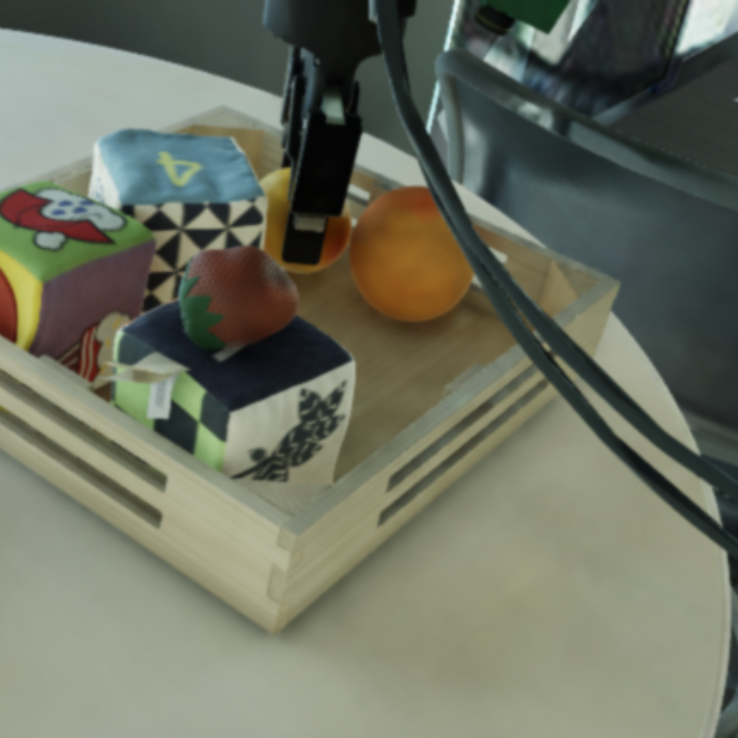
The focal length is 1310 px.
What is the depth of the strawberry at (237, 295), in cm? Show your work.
Actual size: about 4.9 cm
Endpoints: (179, 305), (295, 286)
Size in pixels = sqrt((295 - 179)^2 + (305 - 286)^2) = 118 px
Depth = focal length * actual size / size in pixels = 1310 * 4.9 / 118 = 54.4 cm
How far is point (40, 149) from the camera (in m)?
0.886
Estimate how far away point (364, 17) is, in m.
0.653
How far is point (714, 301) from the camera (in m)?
1.170
